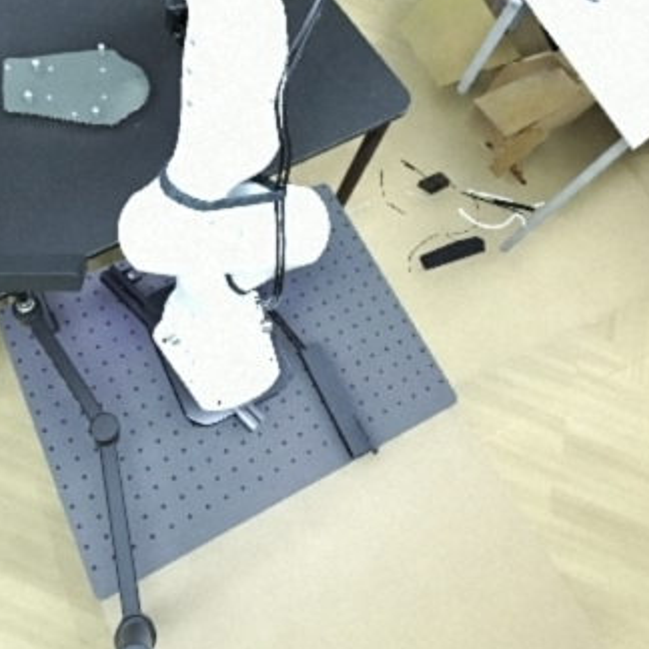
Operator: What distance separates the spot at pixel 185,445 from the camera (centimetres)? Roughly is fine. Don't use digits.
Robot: One hundred eight centimetres.
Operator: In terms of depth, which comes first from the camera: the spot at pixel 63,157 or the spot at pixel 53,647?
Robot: The spot at pixel 63,157.
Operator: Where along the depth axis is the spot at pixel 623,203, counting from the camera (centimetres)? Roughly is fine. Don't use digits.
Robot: Two hundred forty-four centimetres.
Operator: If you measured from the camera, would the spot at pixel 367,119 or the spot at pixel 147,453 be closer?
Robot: The spot at pixel 147,453.
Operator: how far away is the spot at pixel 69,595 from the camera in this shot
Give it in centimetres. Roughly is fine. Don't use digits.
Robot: One hundred sixty-four centimetres.
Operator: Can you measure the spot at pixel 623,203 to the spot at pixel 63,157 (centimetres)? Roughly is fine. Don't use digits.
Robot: One hundred ninety-nine centimetres.
